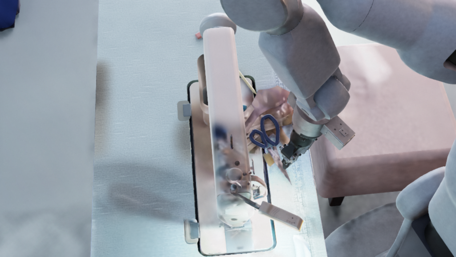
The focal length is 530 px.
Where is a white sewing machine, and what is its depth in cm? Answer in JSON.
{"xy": [221, 131], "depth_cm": 110.7}
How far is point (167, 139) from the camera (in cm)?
136.9
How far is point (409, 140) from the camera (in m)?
1.630
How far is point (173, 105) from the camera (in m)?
1.418
